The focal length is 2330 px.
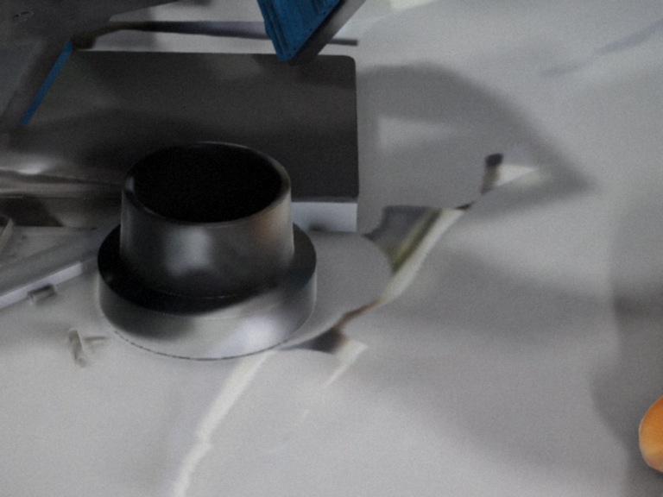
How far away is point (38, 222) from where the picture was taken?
1.757 feet

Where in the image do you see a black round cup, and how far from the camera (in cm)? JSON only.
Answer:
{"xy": [232, 279], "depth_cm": 49.0}

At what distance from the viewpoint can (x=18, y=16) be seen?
1.435 ft

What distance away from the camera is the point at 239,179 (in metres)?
0.514

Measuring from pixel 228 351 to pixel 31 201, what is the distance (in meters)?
0.069

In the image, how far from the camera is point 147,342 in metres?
0.495

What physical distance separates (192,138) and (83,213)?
0.117ft

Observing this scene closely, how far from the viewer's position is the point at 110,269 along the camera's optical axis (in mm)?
501

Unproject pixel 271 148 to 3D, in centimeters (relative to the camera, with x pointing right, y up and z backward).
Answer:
(-1.4, 2.4, -55.0)

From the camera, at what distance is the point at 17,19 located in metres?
0.439

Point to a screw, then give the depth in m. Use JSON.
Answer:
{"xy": [73, 335], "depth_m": 0.496}

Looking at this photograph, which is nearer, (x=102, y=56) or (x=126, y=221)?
(x=126, y=221)

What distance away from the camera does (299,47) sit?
0.565 metres

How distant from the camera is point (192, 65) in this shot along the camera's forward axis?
0.584 metres

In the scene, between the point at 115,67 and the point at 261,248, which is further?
the point at 115,67

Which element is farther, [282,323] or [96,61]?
[96,61]

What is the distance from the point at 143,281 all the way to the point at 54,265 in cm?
3.0

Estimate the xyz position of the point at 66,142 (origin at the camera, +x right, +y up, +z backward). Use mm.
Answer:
(-63, 25, -550)
